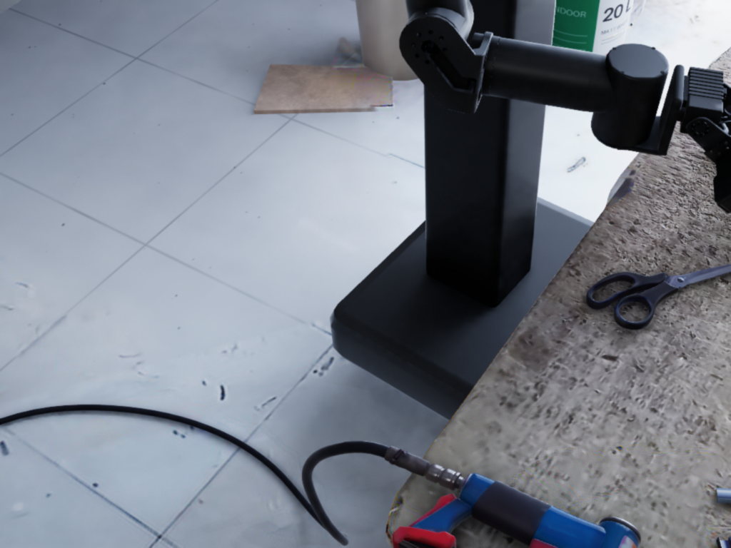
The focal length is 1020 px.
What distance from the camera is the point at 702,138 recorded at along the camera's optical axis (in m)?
1.252

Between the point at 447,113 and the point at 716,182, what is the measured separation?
0.656m

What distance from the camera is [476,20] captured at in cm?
163.0

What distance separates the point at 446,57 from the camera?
4.131 ft

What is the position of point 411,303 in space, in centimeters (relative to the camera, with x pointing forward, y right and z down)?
(210.9, 9.6, 6.2)

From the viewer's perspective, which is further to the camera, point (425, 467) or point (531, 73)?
point (531, 73)

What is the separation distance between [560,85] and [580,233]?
0.987m

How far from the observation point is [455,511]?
41.37 inches

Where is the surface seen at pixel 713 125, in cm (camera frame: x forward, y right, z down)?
(123.5, 42.3, -18.0)

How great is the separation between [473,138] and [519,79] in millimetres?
524

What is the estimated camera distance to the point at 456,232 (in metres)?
2.006

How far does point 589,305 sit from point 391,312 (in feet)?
2.841

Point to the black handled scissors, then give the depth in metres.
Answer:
[654, 290], 1.264 metres

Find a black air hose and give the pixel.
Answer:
(314, 499)

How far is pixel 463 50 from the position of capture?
1243mm

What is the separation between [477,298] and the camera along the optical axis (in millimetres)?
2095

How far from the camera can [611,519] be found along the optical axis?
1.019 metres

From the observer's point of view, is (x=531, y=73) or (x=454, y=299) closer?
(x=531, y=73)

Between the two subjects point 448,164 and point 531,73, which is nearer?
point 531,73

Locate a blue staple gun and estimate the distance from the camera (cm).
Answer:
[532, 516], 103.1 cm
